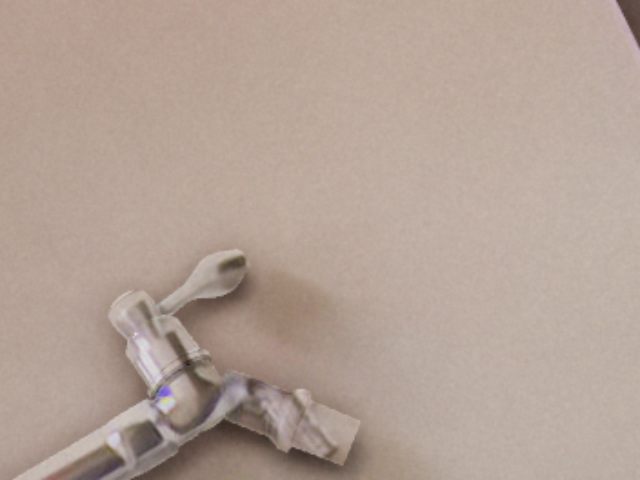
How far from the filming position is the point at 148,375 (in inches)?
24.91

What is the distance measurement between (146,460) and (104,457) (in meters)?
0.017

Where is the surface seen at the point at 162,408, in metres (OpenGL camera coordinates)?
(-0.062, -0.066, -0.622)

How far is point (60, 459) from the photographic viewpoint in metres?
0.606

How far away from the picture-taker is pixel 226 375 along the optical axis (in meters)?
0.636

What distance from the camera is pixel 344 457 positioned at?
63.0cm

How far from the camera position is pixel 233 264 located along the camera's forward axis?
2.202ft

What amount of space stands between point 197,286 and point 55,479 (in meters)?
0.106

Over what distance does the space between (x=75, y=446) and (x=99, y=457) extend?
0.036 ft

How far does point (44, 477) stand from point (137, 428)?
40mm

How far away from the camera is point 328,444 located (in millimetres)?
629

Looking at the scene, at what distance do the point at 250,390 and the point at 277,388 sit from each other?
0.040 ft

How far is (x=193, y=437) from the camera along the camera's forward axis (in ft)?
2.069

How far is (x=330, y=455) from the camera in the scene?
63.1 cm

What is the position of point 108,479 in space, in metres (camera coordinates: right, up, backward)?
(-0.081, -0.092, -0.608)

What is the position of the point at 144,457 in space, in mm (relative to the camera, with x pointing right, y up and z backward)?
(-68, -84, -614)

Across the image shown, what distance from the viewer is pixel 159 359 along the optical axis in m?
0.630

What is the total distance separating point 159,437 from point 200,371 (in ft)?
0.102
